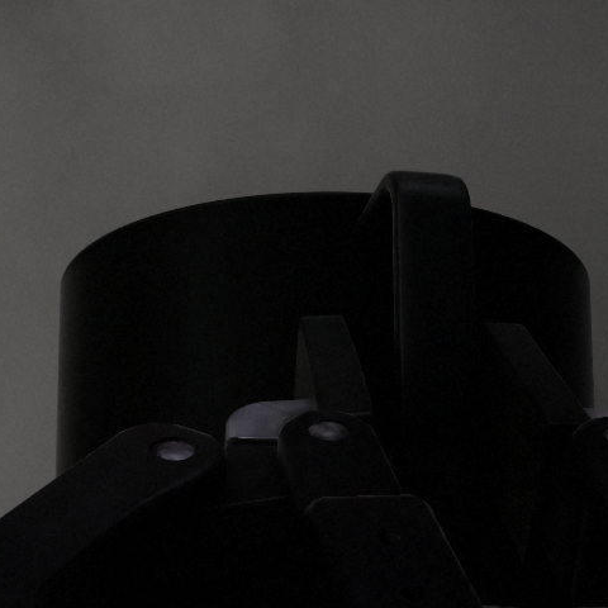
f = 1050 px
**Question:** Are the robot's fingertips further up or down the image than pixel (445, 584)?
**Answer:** Up

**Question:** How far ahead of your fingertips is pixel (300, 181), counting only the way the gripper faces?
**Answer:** Roughly 181 millimetres

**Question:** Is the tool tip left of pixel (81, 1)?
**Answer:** No

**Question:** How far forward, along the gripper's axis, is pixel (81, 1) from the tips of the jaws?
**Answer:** Roughly 229 millimetres

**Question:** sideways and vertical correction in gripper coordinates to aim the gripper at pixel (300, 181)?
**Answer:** 3 millimetres to the left; 13 millimetres down

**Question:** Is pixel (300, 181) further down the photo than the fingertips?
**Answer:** No

